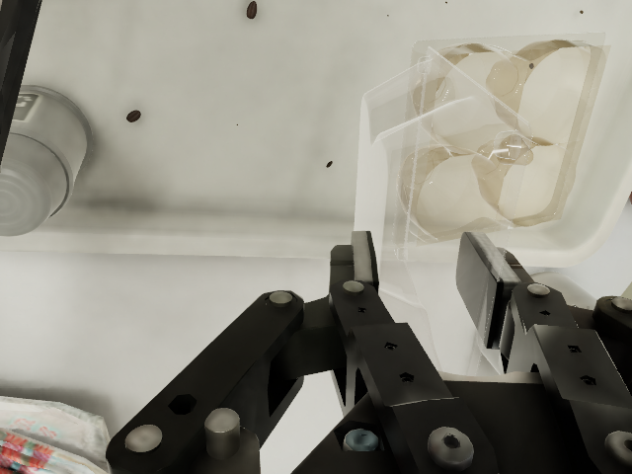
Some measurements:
Question: Need the closer of the egg carton seen at (485,100) and point (457,430) to the camera.
Answer: point (457,430)

Question: Give an estimate of the distance between point (457,430) and the egg carton seen at (485,100).
Answer: 10.0 cm

Question: Which one is more in the foreground, point (114,414) or point (240,72)?
Answer: point (240,72)

Question: I need to know: is point (520,271) nearer the camera than point (42,405) is?
Answer: yes

Question: Along the viewing direction, how far away is point (41,124)?
Answer: 19.1 cm

Question: I'd like to know the distance between point (520,271) and point (240,72).
Answer: 16.0 cm

Question: Point (222,181) is how far from the camera?
Answer: 26.4 cm

